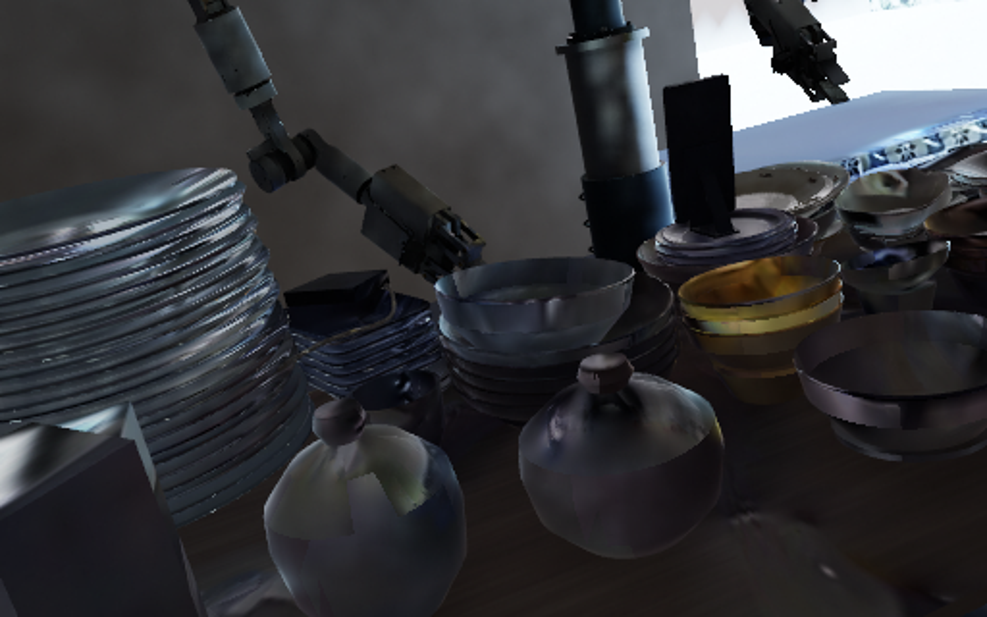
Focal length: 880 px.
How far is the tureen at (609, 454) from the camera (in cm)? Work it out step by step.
Real size ≈ 13.4 cm
Opposite edges: (534, 414), (711, 509)
Size in the image = √((711 − 534)² + (509 − 414)²) = 201 px
Depth = focal length × real size / size in the image = 880 × 13.4 / 201 = 58.7 cm
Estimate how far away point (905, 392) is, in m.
0.702
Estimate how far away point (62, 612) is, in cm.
36.6
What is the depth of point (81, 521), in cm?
37.5
